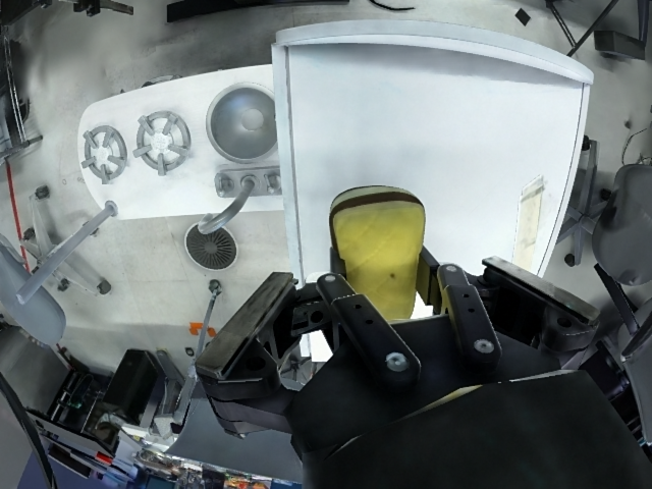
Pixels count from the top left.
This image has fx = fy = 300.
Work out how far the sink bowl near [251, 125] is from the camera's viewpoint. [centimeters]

Around 60.1 cm.

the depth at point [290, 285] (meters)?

Around 0.119 m.

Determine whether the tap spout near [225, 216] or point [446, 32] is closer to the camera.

Point [446, 32].

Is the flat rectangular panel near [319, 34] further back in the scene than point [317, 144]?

No.

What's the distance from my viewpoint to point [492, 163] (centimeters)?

Around 20.3 cm.

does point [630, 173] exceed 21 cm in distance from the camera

Yes.

